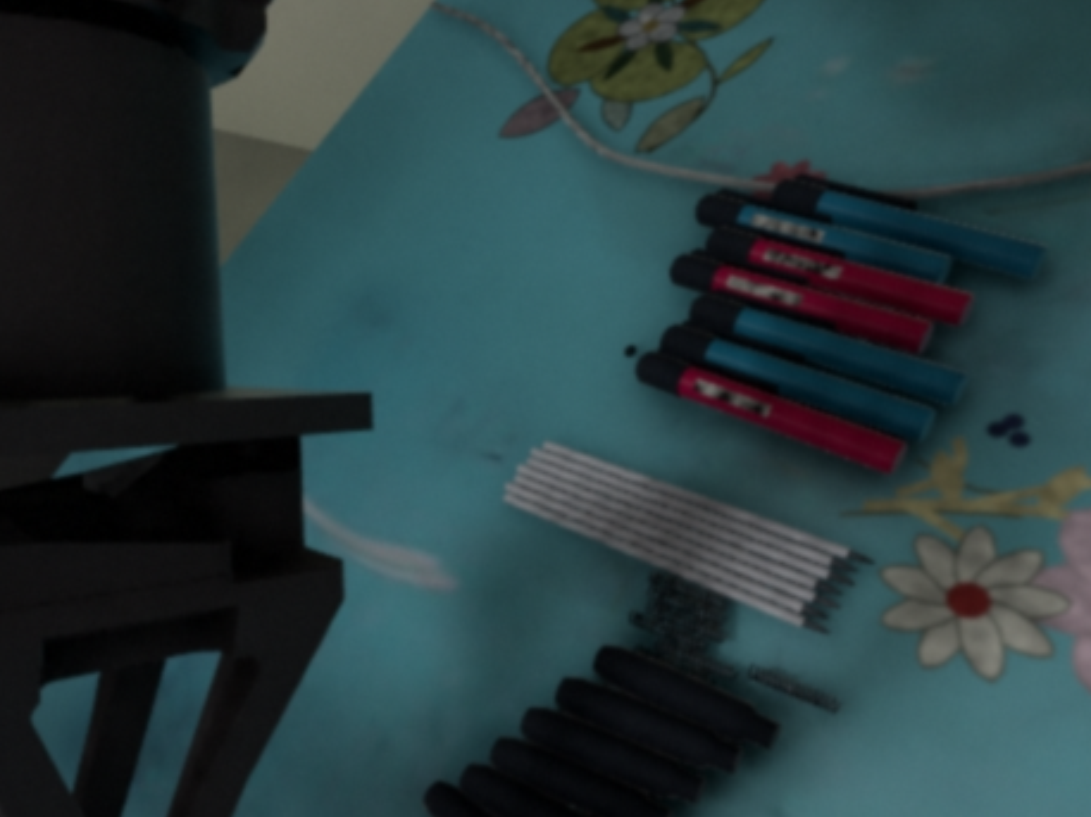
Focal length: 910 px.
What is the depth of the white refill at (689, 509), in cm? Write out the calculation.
Actual size: about 10.5 cm
Edges: (531, 451), (857, 571)
Size in pixels = sqrt((857 - 531)^2 + (571 - 451)^2) = 347 px
Distance from the camera = focal length * actual size / size in pixels = 910 * 10.5 / 347 = 27.5 cm
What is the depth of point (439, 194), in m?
0.394
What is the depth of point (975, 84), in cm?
31.2
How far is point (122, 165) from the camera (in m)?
0.137
